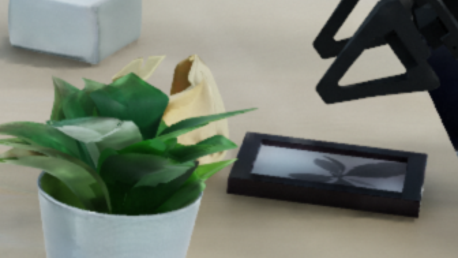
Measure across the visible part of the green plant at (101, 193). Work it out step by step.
True span: about 13.5 cm
Endpoints: (4, 152), (191, 232)
Span in the image = sqrt((191 - 4)^2 + (232 - 152)^2) = 203 px
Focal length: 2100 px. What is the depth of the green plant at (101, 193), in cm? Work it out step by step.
Depth = focal length * true span / span in the image = 2100 * 13.5 / 203 = 139.7 cm
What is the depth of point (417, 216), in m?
1.65
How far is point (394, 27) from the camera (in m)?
1.38
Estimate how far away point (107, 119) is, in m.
1.35
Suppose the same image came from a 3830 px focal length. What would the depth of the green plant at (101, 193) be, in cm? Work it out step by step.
Depth = focal length * true span / span in the image = 3830 * 13.5 / 203 = 254.7 cm
